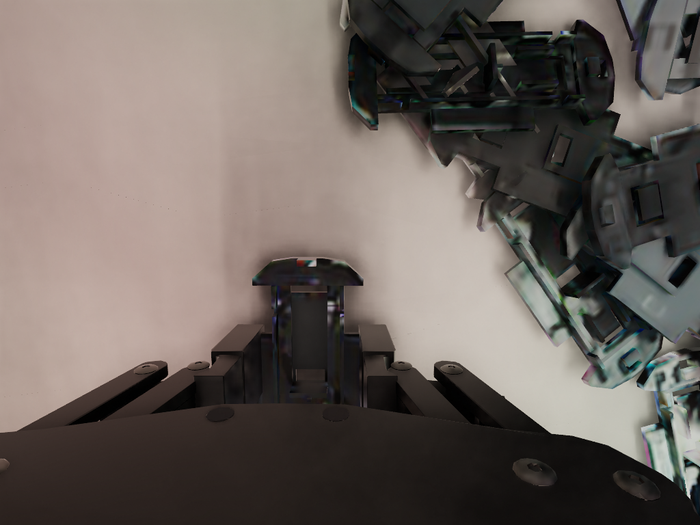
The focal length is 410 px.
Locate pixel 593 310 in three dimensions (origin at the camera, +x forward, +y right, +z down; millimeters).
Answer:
(112, 67, 13)

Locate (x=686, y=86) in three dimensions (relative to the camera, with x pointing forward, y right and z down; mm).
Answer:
(104, 87, -45)

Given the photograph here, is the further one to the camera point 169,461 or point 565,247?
point 565,247

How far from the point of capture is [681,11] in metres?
0.095

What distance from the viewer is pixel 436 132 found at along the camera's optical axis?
10.0 cm

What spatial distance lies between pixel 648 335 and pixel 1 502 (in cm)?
13.8

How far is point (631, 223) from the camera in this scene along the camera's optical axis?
3.76 inches

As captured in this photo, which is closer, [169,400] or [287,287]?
[169,400]

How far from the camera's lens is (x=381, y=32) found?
0.094 meters

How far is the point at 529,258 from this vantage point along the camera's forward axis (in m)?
0.105

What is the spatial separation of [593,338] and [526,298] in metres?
0.022

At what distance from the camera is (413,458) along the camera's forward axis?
0.046m

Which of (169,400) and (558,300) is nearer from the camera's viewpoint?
(169,400)

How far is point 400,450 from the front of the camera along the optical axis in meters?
0.048

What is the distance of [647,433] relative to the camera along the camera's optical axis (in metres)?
0.118

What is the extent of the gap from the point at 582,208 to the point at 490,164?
2.5cm

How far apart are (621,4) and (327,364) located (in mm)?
114

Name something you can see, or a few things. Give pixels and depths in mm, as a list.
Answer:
- black chassis [534, 81]: 97 mm
